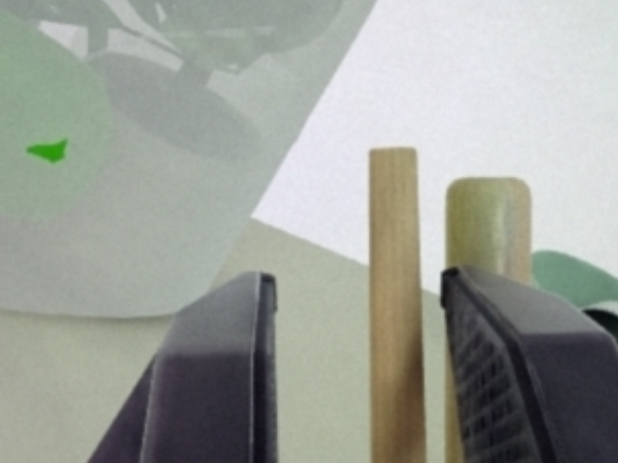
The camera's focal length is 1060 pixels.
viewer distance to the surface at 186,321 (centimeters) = 8.4
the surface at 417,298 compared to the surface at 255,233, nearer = surface at 417,298
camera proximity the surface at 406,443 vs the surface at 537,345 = surface at 537,345
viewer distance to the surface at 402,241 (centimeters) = 10.3
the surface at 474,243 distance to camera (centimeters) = 10.7
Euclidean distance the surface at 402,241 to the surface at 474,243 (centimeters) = 0.8
